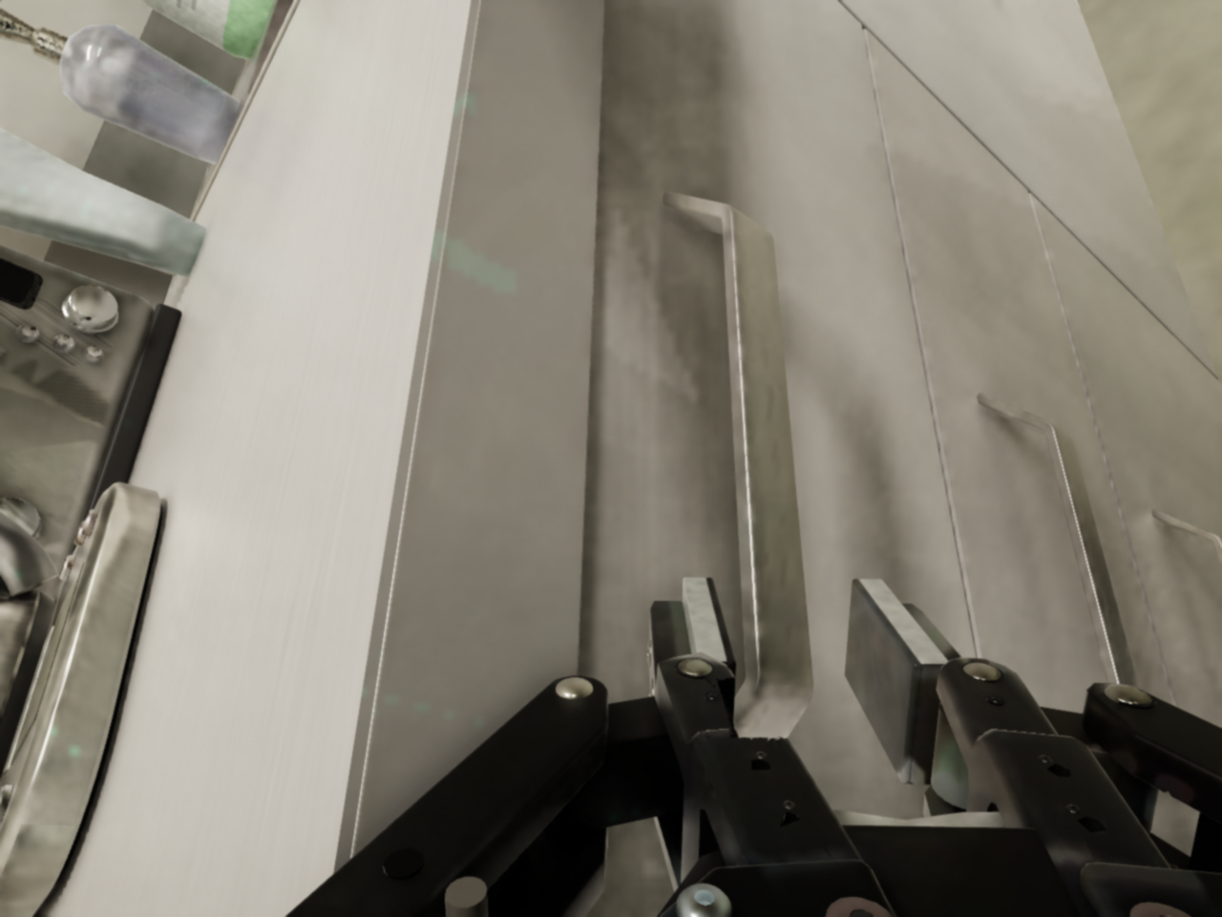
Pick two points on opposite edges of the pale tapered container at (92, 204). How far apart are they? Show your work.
Actual size ≈ 5.1 cm
Endpoints: (73, 246), (104, 180)
Apparent size = sqrt((104 - 73)^2 + (246 - 180)^2) = 73 px
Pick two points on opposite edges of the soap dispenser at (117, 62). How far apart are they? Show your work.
Actual size ≈ 7.5 cm
Endpoints: (95, 116), (130, 33)
Apparent size = sqrt((130 - 95)^2 + (116 - 33)^2) = 90 px
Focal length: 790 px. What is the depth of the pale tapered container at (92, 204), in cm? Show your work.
Depth = focal length * actual size / apparent size = 790 * 5.1 / 73 = 55.2 cm
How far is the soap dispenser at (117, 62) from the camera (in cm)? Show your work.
Depth = focal length * actual size / apparent size = 790 * 7.5 / 90 = 65.8 cm
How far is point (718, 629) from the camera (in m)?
0.138
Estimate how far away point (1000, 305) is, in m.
0.420
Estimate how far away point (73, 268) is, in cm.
71.5
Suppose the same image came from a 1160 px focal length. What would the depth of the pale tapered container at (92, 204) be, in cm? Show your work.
Depth = focal length * actual size / apparent size = 1160 * 5.1 / 73 = 81.0 cm
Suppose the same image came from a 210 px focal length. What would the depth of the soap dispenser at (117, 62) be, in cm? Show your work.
Depth = focal length * actual size / apparent size = 210 * 7.5 / 90 = 17.5 cm
